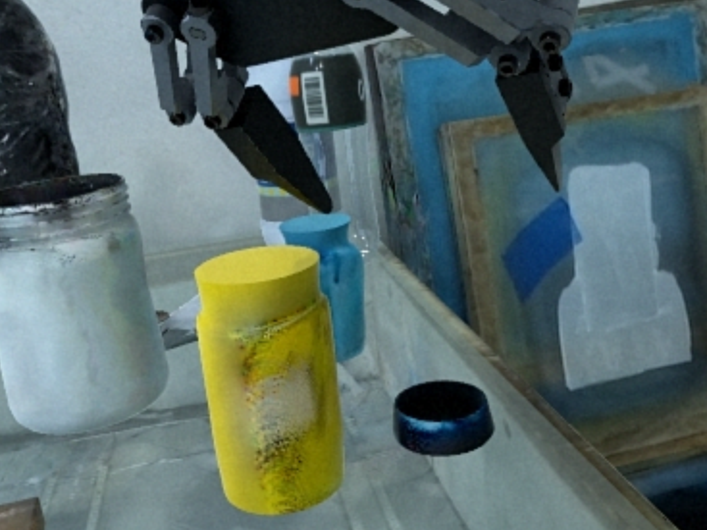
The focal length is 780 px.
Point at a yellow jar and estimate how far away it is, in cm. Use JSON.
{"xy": [274, 288], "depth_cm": 31.2}
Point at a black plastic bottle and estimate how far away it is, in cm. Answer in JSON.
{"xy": [8, 122], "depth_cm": 58.1}
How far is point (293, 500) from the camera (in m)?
0.34
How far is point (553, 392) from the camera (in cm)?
95.8
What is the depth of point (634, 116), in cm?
94.9
